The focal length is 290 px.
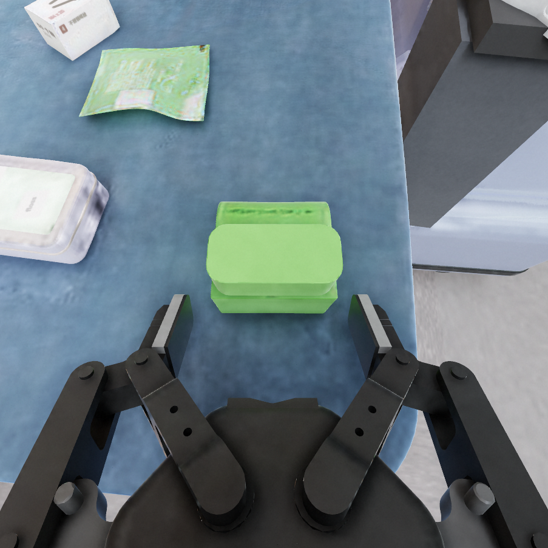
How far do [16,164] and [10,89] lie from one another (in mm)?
123

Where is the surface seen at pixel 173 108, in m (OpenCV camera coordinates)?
(-0.081, -0.133, 0.226)

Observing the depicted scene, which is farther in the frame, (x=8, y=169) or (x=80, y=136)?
(x=80, y=136)

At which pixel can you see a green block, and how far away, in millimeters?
[267,266], 129 millimeters

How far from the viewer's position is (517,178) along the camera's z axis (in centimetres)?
64.8

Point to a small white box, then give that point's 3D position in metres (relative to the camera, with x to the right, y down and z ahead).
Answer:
[68, 9], at (-0.171, -0.220, 0.230)

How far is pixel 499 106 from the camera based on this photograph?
0.327 m

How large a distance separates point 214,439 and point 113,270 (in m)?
0.145

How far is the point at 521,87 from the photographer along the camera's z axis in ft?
0.998

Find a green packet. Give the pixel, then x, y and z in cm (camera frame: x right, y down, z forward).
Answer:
(180,78), at (-8.0, -16.6, 23.9)

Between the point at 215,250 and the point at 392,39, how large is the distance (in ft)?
0.941

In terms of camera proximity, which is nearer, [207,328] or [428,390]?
[428,390]

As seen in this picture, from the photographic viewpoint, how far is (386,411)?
93 mm

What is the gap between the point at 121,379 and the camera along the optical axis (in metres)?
0.112

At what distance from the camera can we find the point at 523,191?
0.636 m

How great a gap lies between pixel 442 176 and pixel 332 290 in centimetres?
40.3

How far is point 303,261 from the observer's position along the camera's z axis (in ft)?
0.425

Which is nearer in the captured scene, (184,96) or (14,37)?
(184,96)

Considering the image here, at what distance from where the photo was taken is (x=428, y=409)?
0.117m

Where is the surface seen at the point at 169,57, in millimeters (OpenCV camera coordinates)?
(-93, -192, 249)
